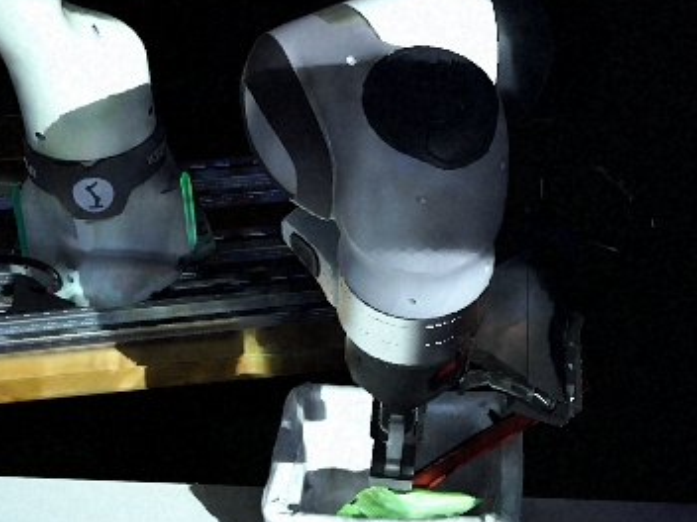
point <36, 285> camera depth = 127.7 centimetres.
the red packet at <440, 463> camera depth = 105.2 centimetres.
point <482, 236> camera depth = 71.8 centimetres.
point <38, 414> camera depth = 128.3 centimetres.
